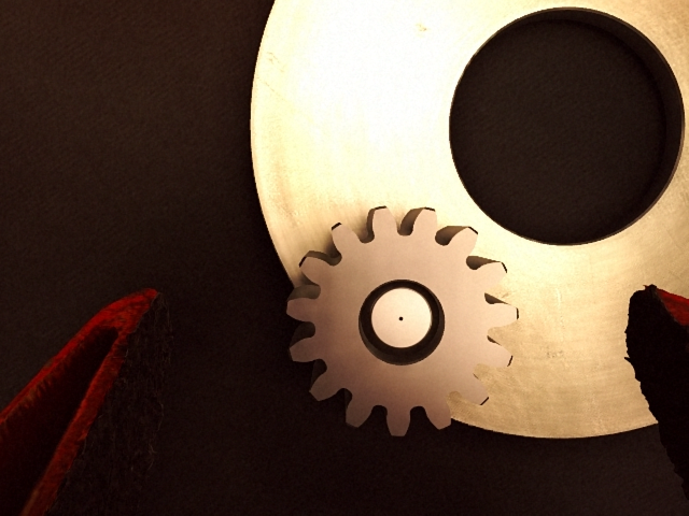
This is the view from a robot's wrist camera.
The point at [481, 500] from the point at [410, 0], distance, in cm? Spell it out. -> Eleven centimetres
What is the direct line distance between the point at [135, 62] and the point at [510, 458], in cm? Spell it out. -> Thirteen centimetres
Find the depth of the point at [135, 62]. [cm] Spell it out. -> Fifteen centimetres
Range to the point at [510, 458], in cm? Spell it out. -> Sixteen centimetres
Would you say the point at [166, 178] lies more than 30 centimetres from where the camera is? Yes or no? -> No
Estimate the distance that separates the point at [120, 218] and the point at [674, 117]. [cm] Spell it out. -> Thirteen centimetres
